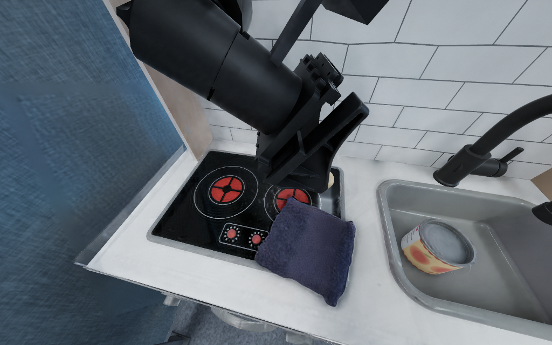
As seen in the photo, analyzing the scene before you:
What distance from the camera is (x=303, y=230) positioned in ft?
0.75

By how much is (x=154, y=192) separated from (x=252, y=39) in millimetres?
284

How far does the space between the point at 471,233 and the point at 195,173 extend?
49.3 cm

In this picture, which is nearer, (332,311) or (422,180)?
(332,311)

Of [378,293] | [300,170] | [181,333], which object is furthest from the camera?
[181,333]

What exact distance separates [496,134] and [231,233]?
1.199 feet

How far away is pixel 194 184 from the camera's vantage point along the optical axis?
291mm

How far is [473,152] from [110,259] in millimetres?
514

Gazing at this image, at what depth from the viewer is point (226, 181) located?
29.3 centimetres

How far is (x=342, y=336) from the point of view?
168mm

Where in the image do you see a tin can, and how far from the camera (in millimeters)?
[418, 253], 245 millimeters

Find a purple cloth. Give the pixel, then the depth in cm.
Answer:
(307, 241), 21.8 cm

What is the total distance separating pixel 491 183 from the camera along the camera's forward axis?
284 mm

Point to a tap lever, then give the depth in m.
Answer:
(503,163), 0.244 m

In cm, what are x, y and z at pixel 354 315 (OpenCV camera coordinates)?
(8.2, 15.0, 17.8)

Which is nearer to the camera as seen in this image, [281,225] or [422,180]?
[281,225]

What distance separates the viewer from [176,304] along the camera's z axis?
240mm

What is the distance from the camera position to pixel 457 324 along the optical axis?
171 millimetres

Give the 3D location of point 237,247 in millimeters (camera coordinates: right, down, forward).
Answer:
(-50, 98, 221)

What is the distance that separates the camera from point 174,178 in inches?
12.03
